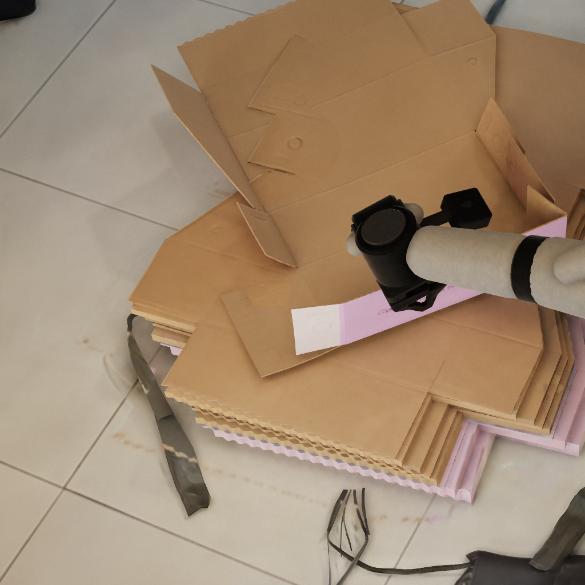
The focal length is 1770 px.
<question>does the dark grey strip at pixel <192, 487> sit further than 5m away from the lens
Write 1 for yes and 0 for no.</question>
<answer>0</answer>
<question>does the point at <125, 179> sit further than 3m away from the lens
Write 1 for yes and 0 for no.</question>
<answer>0</answer>
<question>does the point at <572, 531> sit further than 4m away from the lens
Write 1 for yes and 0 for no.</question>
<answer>0</answer>
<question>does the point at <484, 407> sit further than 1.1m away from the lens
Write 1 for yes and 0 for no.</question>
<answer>1</answer>
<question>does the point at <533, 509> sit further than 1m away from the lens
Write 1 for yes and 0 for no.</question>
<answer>1</answer>
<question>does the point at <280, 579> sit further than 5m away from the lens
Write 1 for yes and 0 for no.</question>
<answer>0</answer>
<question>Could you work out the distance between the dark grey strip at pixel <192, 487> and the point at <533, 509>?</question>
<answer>Approx. 0.40m.</answer>
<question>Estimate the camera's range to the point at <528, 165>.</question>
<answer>Approx. 2.08m.</answer>
